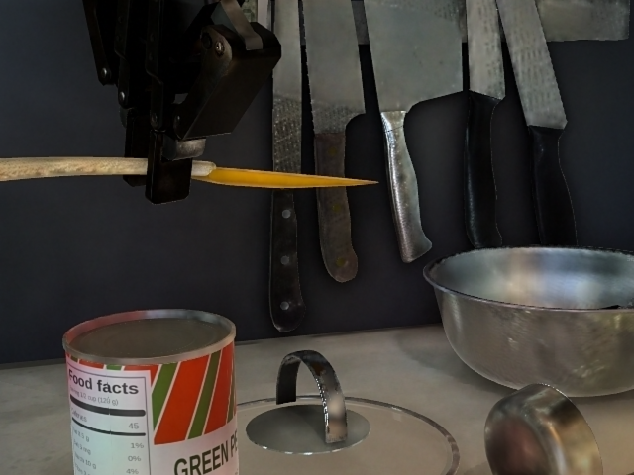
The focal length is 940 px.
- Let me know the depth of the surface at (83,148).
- Somewhere near 71.3 centimeters.
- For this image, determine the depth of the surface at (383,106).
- Around 74.8 centimeters.
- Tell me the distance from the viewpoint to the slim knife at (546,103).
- Roughly 78.8 centimeters.
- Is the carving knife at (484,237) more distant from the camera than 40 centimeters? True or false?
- true
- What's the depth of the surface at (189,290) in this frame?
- I'd say 75.4 centimeters.
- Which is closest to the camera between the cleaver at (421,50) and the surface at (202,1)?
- Going with the surface at (202,1).
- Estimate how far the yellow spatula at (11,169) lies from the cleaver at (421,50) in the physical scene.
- About 42.4 centimeters.
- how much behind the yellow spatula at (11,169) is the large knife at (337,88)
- My estimate is 33.2 centimeters.
